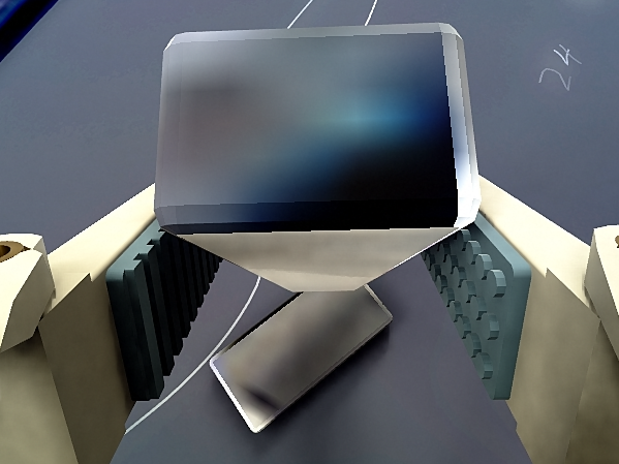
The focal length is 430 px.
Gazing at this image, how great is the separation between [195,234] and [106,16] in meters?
0.43

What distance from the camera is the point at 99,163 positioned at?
1.149 ft

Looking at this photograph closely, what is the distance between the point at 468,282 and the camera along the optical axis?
0.197ft

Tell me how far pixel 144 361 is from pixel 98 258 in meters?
0.01

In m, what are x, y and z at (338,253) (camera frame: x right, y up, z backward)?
(0.005, -0.004, -0.076)

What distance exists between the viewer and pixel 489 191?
0.07 metres

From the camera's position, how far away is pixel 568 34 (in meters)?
0.38

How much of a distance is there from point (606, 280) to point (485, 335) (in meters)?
0.02

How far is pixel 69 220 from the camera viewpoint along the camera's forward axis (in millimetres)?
337

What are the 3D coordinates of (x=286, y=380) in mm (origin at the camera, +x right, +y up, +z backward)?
(-14, -93, -278)

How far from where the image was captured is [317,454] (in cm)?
28.8

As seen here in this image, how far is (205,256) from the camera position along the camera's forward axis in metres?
0.08

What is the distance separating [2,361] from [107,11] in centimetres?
45.0

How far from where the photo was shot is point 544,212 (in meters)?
0.33

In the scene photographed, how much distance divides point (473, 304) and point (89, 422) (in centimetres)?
4.7

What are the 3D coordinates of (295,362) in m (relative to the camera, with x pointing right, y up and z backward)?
(-0.009, -0.082, -0.281)

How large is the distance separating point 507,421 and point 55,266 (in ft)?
1.03

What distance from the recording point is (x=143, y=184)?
344 millimetres
